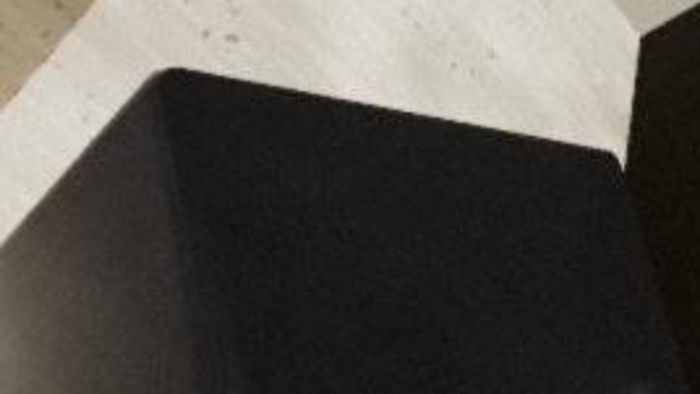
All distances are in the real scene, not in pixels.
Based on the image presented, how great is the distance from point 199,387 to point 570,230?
0.13m

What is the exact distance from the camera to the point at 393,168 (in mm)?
164

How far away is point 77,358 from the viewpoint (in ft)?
0.50

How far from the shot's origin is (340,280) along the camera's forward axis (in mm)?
141

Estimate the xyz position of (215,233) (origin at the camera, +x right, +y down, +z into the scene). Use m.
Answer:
(-0.023, 0.007, 0.126)

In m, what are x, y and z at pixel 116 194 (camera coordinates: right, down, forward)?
(-0.045, 0.000, 0.141)

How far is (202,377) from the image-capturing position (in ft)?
0.38

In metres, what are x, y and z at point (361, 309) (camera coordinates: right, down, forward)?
(0.002, 0.022, 0.142)

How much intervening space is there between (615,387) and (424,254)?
74mm

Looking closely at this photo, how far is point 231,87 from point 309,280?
40 millimetres

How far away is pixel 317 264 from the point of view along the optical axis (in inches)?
5.45

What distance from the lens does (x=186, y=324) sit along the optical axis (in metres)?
0.12

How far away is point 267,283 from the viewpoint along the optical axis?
12.9cm

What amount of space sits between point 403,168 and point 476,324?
39mm

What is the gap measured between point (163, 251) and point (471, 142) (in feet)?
0.30

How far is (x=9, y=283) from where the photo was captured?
7.39 inches

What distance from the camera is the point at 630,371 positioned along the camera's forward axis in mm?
200
